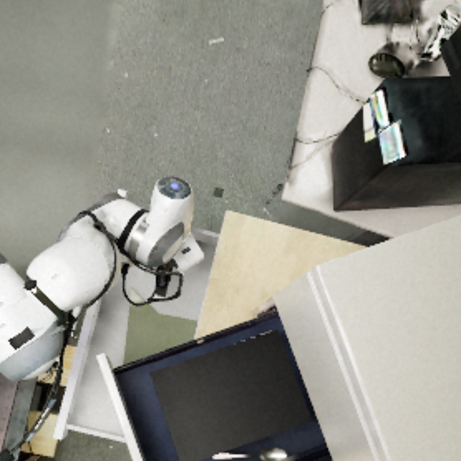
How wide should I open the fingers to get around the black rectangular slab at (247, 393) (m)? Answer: Approx. 0.29 m
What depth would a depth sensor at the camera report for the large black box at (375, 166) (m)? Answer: Approx. 1.54 m
